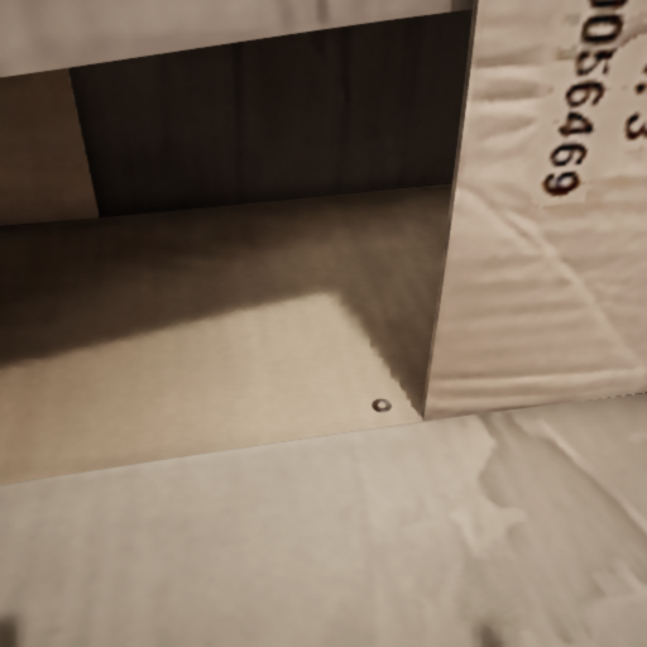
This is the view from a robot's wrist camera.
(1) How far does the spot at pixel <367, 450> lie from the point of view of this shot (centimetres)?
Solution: approx. 21.8 centimetres
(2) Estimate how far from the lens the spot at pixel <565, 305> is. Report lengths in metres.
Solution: approx. 0.211 metres
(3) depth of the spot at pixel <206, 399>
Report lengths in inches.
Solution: approx. 9.5 inches
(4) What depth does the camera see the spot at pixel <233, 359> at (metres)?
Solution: approx. 0.257 metres
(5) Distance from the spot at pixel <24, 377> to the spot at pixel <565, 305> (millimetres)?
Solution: approx. 175 millimetres
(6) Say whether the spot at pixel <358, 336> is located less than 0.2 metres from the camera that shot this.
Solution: nope
